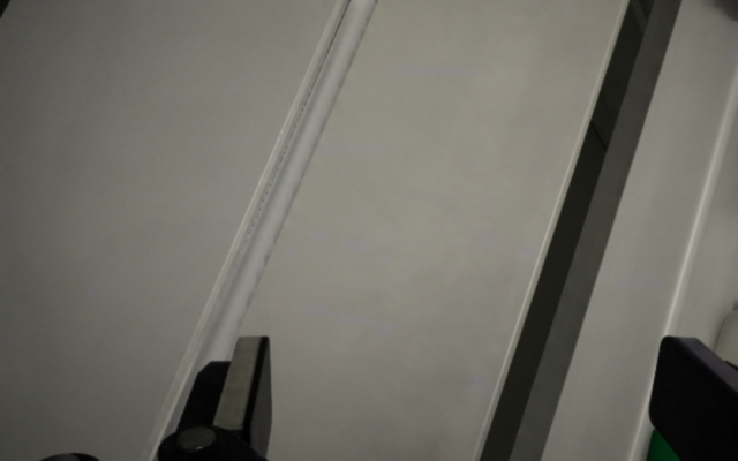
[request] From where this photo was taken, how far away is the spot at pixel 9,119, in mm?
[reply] 661
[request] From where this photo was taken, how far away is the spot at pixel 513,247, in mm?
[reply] 321
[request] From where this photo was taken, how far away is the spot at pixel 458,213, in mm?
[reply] 344
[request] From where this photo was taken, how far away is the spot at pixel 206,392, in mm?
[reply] 130
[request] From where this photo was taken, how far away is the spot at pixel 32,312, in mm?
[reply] 510
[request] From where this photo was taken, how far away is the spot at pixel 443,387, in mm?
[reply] 311
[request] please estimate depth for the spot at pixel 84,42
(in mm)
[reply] 641
